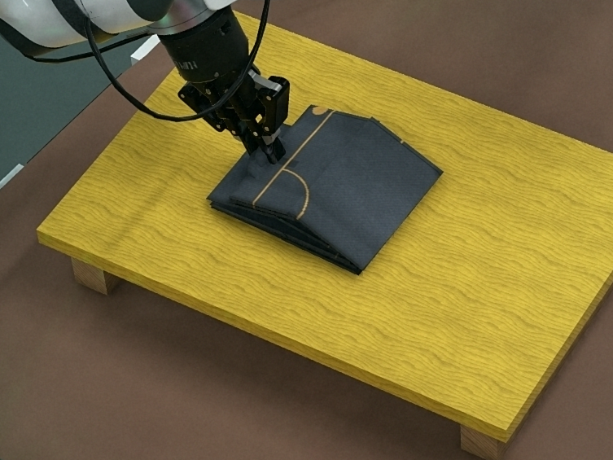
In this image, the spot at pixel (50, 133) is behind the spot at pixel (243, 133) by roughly one hundred twenty-six centimetres.
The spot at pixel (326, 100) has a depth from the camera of two hundred seventy-eight centimetres.
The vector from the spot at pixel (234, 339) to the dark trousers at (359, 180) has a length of twenty-one centimetres.
